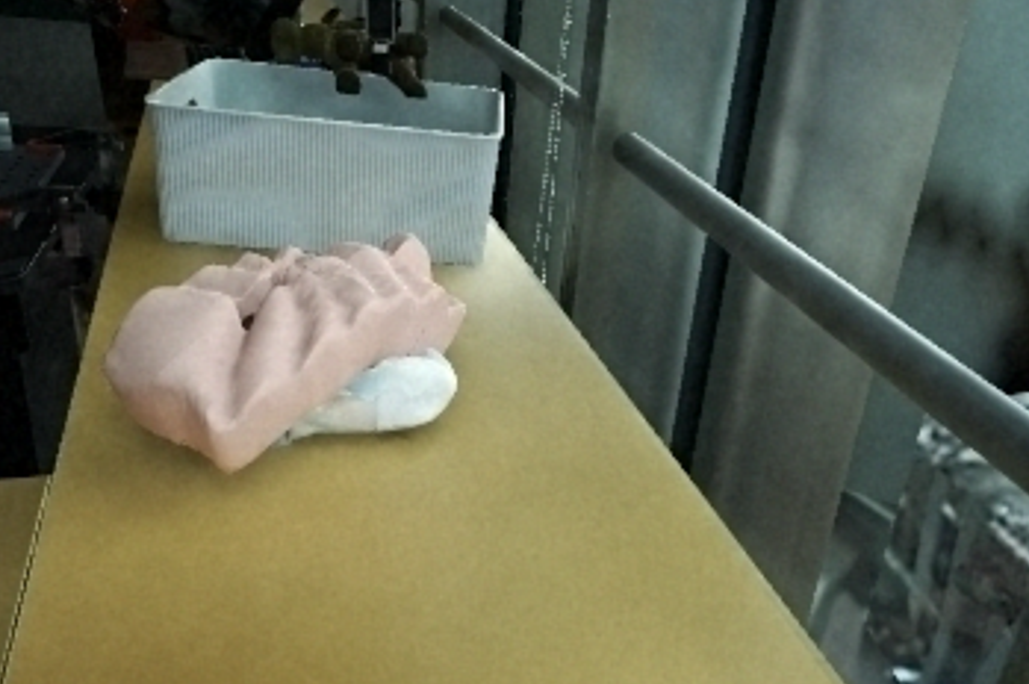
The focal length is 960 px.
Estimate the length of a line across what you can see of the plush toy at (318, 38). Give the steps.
Real size ≈ 13.2 cm
Opposite edges: (277, 18), (371, 65)
Size in pixels = √((371 − 277)² + (65 − 18)²) = 105 px
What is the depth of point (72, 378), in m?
2.22
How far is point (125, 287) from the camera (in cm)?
96.3
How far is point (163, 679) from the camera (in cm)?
52.3
